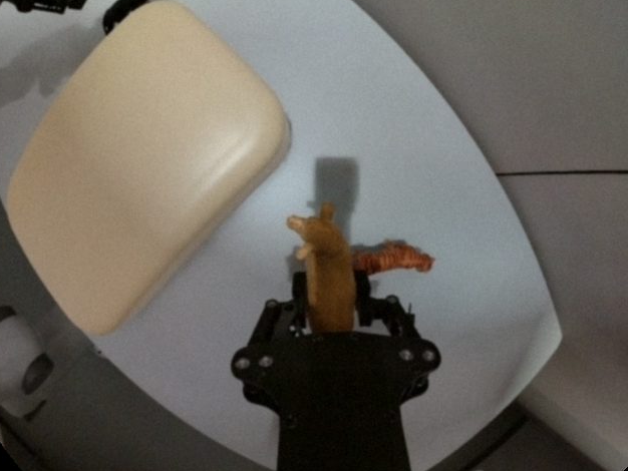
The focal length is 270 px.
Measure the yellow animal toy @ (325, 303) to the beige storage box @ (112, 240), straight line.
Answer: roughly 198 mm
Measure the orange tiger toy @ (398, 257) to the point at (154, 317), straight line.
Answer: roughly 303 mm
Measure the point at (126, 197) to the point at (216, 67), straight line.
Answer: roughly 134 mm
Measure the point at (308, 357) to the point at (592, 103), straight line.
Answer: roughly 288 mm
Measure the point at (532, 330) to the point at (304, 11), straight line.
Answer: roughly 643 mm
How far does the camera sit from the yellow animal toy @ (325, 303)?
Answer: The yellow animal toy @ (325, 303) sits about 145 mm away.
